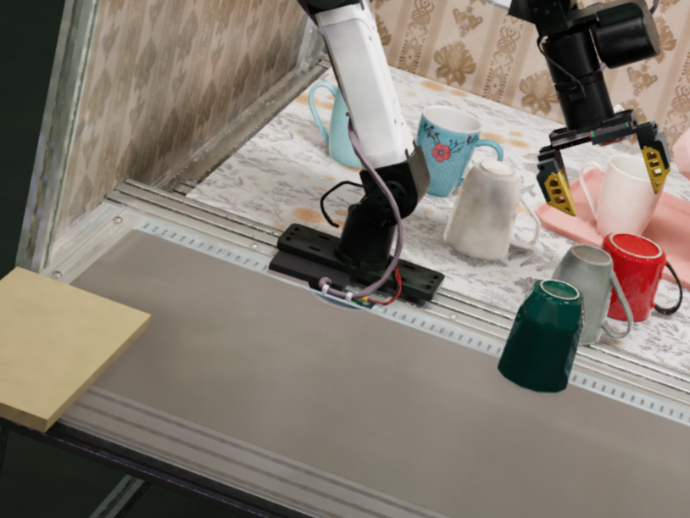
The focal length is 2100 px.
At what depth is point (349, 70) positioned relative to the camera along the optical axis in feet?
7.939

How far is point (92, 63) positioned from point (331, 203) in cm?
45.8

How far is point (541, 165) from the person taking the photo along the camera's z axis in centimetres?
238.5

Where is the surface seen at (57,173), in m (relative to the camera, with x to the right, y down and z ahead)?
(-0.312, -0.093, 2.289)

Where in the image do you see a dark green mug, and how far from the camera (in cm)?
[547, 320], 232.9 cm

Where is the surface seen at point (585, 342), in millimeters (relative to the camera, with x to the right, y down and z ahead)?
(288, 101, 2507)

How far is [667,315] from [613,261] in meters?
0.125

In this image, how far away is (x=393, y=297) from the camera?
247.3cm

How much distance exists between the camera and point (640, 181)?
2.750 m

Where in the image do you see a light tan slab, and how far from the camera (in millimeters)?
(58, 342), 2171 millimeters

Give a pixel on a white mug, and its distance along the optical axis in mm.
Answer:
[486, 239], 2647 mm

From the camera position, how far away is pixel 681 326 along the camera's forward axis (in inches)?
103.24

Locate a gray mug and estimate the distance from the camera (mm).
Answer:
[581,270], 2474 mm

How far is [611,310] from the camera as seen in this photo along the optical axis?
258.9cm

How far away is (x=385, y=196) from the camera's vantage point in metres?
2.446

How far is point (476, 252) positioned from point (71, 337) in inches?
25.75

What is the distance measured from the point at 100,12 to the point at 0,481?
1248 mm

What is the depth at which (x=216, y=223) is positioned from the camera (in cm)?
257.3

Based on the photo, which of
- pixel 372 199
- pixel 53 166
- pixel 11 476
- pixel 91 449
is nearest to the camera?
pixel 91 449

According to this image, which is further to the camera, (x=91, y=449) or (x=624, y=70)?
(x=624, y=70)

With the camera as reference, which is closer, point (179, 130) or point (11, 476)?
point (179, 130)
